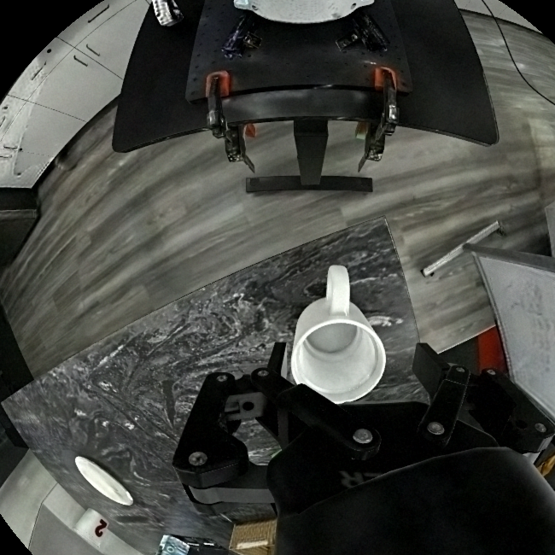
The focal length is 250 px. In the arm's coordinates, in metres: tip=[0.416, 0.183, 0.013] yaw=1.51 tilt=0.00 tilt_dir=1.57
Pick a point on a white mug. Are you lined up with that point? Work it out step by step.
White mug: pixel (330, 352)
Going straight down, the gripper lands at: (340, 321)
Error right in the image ≈ 0.002 m
Error up in the image ≈ -0.069 m
Image right, in the arm's axes = (cos(yaw), sin(yaw)) = (cos(1.51), sin(1.51)) = (0.061, 0.998)
Image up, in the arm's axes = (-sin(yaw), cos(yaw)) = (-0.998, 0.061)
Move = error right × image right + error up × image up = 0.002 × (0.061, 0.998) + (-0.069) × (-0.998, 0.061) = (0.069, -0.002) m
Target = tip + move = (0.416, 0.183) + (0.069, -0.002) = (0.485, 0.181) m
Length of the move = √(0.069² + (-0.002)²) = 0.069 m
Lined up (within 0.02 m)? 0.069 ≥ 0.02, so no
